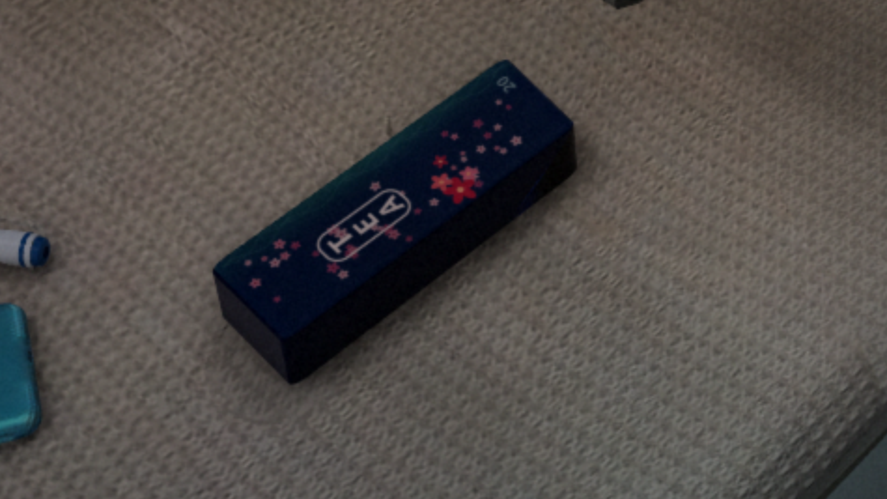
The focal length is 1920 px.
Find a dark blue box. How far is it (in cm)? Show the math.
Pixel: (452, 199)
Edge pixels: (241, 336), (550, 100)
Size in the image = √((550 − 241)² + (336 − 100)²) = 389 px
Actual size ≈ 17.3 cm
Distance from the camera = focal length × actual size ÷ size in the image = 1920 × 17.3 ÷ 389 = 85.4 cm
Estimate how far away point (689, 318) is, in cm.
81.7
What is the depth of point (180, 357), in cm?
80.4
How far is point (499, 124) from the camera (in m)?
0.849
